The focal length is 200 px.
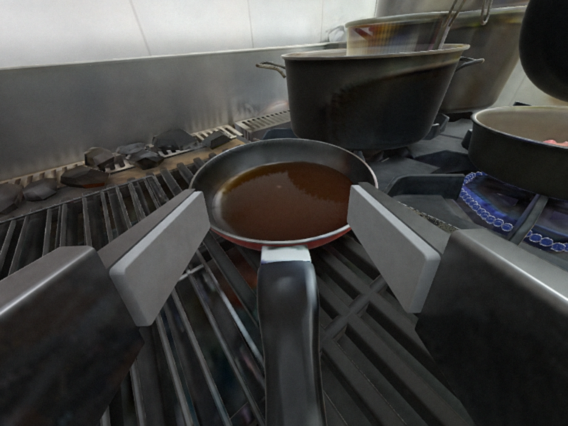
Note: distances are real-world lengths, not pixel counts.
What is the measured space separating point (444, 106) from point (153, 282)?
602mm

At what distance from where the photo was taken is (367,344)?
0.128 meters

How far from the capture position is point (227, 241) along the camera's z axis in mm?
206

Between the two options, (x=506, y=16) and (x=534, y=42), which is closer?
(x=534, y=42)

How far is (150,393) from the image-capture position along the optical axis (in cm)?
11.2

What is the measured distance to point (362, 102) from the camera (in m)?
0.274

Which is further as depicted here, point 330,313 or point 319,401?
point 330,313

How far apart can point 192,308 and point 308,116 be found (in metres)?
0.310

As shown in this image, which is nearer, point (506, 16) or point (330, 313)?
point (330, 313)

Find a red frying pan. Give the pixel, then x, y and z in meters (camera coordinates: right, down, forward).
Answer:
(265, 214), at (-0.018, 0.001, 0.199)

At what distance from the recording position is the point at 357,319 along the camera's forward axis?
0.139 meters

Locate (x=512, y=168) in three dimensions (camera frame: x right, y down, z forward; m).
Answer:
(0.243, -0.048, 0.215)

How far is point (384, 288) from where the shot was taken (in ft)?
0.534

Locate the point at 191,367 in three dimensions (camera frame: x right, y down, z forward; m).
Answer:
(-0.056, 0.092, 0.121)

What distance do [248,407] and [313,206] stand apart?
0.504 feet

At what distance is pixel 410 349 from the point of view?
0.134 meters

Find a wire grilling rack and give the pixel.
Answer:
[45,243]

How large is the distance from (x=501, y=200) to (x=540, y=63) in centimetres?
14.9

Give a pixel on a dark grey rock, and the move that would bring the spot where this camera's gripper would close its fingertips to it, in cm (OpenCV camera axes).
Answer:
(160, 141), offset (-23.6, -13.5, 30.1)

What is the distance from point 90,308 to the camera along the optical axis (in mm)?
37

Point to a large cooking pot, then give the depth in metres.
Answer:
(367, 101), 0.272 metres
